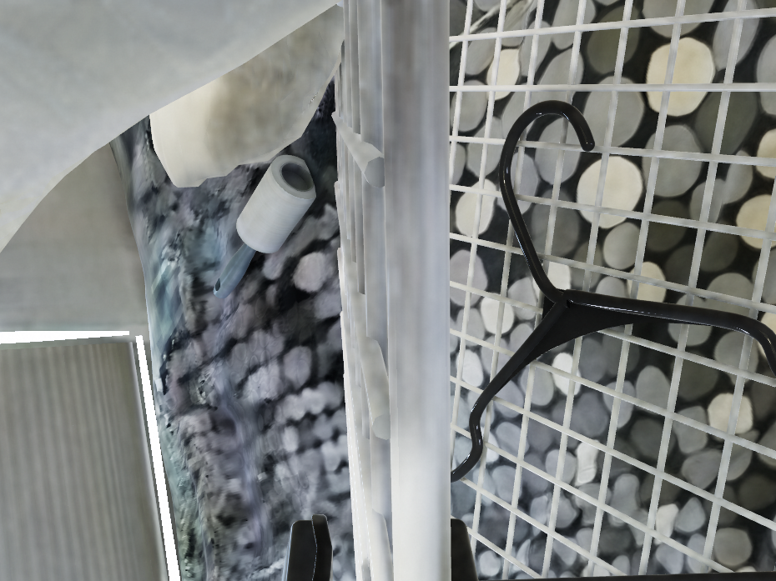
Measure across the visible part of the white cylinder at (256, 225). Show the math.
True span ≈ 6.0 cm
Opposite edges: (239, 215), (283, 242)
Span in the image = √((283 - 239)² + (242 - 215)²) = 52 px
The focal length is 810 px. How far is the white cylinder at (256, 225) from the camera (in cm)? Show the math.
Depth = focal length · true span / span in the image = 810 · 6.0 / 52 = 93.5 cm
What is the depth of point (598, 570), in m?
0.555
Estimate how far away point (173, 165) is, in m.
0.249
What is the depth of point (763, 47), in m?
0.445
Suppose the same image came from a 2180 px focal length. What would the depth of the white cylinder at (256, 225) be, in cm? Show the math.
Depth = focal length · true span / span in the image = 2180 · 6.0 / 52 = 251.5 cm
